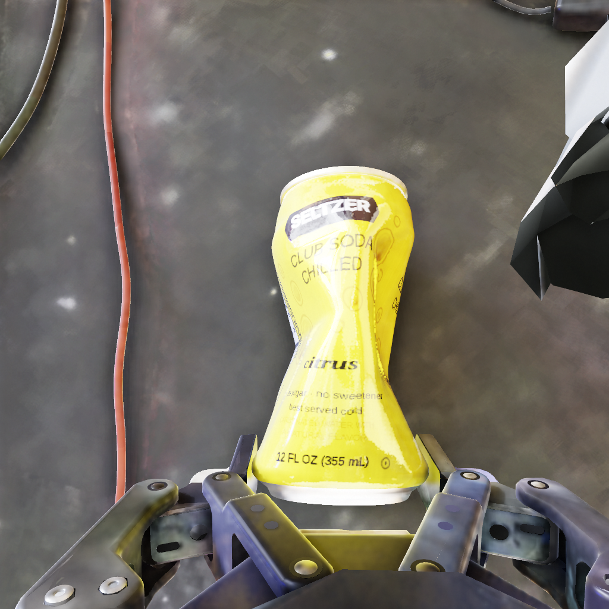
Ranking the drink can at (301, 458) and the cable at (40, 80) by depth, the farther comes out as the cable.
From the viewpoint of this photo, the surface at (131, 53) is 256 millimetres away.
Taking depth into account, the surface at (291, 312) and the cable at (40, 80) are 179 millimetres apart.
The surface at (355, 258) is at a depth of 158 millimetres.
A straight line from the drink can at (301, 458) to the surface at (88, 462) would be 119 millimetres long.
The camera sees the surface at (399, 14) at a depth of 262 millimetres.
